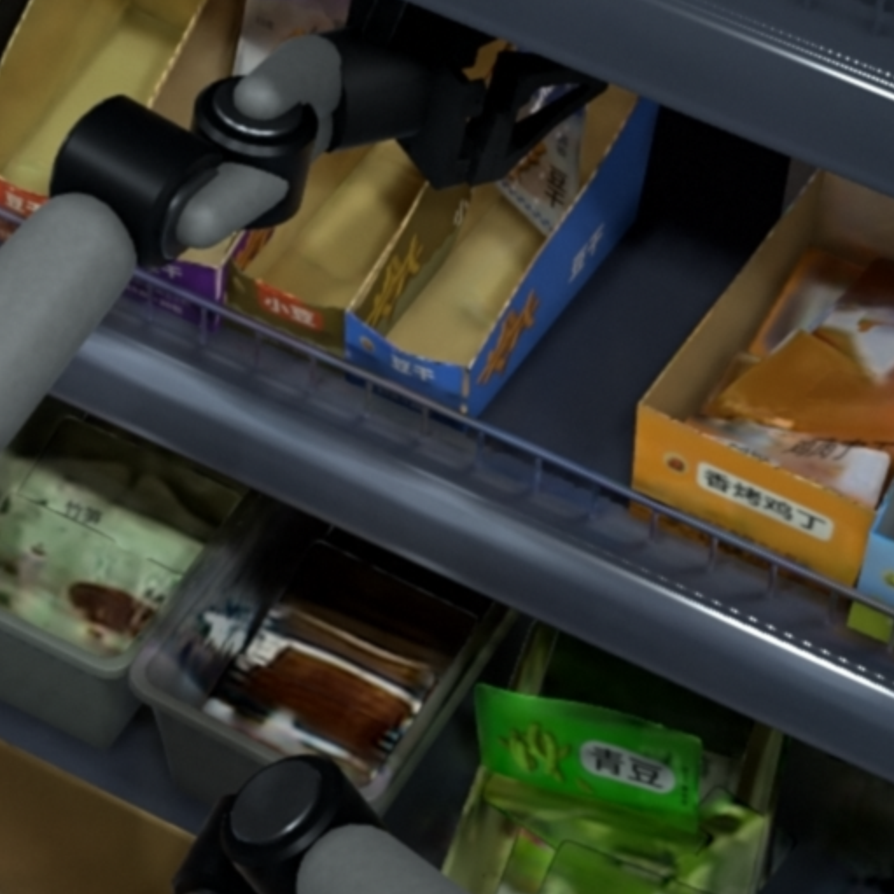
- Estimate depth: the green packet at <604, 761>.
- Depth: 218 centimetres.
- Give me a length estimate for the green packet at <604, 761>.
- It comes to about 12 centimetres.
